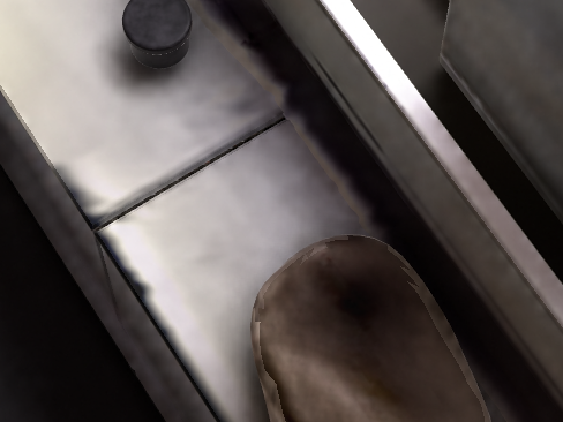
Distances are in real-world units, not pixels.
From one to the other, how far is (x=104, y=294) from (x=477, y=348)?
0.314 ft

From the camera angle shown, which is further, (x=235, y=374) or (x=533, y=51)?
(x=235, y=374)

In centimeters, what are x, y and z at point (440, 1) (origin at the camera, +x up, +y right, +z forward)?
(3.7, 2.8, 32.2)

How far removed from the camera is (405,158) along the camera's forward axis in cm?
31.8

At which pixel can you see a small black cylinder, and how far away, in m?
(163, 42), 0.337 m

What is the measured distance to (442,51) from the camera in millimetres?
310

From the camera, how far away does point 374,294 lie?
30.9 cm

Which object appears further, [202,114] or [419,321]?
[202,114]

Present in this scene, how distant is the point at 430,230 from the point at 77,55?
77 mm

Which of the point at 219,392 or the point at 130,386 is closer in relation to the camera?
the point at 219,392

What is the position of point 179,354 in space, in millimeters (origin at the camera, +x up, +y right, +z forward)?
(-26, -19, 327)

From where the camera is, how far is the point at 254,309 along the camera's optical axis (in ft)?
1.03

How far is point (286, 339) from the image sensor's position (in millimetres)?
307

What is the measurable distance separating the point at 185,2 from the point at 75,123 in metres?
0.03

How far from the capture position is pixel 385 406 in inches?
11.77

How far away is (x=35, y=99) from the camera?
1.133ft

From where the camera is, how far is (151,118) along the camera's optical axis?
1.128 feet

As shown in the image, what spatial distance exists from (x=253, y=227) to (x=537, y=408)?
0.06 meters
